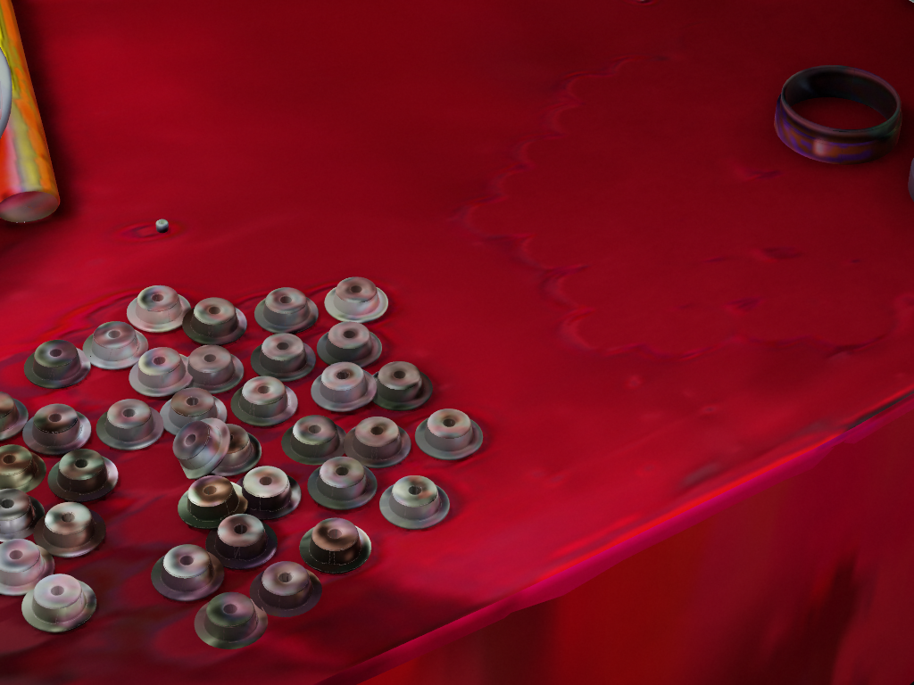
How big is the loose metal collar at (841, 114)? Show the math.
Real size ≈ 7.3 cm
Endpoints: (776, 106), (901, 123)
Size in pixels = √((901 - 776)² + (123 - 106)²) = 126 px
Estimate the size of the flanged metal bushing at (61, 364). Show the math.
Real size ≈ 3.4 cm
Endpoints: (24, 364), (90, 364)
Size in pixels = 90 - 24 = 66 px
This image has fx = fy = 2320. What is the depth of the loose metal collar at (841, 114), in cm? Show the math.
Depth = focal length · real size / size in pixels = 2320 · 7.3 / 126 = 134.4 cm
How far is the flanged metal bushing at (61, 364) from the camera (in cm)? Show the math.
Depth = focal length · real size / size in pixels = 2320 · 3.4 / 66 = 119.5 cm
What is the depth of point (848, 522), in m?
1.217
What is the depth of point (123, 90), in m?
1.385
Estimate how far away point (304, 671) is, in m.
1.033
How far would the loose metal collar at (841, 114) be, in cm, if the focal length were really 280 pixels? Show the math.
Depth = focal length · real size / size in pixels = 280 · 7.3 / 126 = 16.2 cm
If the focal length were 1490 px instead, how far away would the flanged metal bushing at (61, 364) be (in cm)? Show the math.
Depth = focal length · real size / size in pixels = 1490 · 3.4 / 66 = 76.8 cm
